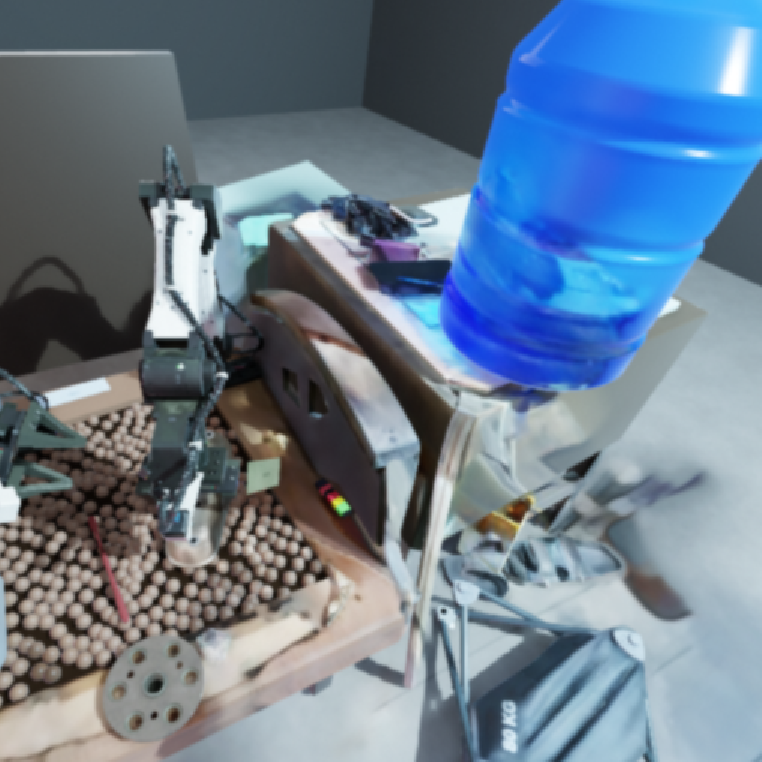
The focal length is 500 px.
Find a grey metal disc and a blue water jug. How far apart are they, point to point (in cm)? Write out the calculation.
Grey metal disc: at (144, 687), depth ≈ 59.2 cm
Blue water jug: at (629, 107), depth ≈ 43.7 cm
Gap in the image plane ≈ 76.3 cm
Depth gap = 59.2 - 43.7 = 15.5 cm
Total distance = sqrt(gap in the image plane^2 + depth gap^2) = sqrt(76.3^2 + 15.5^2) = 77.9 cm
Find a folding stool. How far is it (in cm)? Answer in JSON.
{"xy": [593, 741], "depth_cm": 87.3}
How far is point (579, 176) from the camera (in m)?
0.48
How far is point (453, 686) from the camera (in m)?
0.97
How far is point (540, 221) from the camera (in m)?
0.53
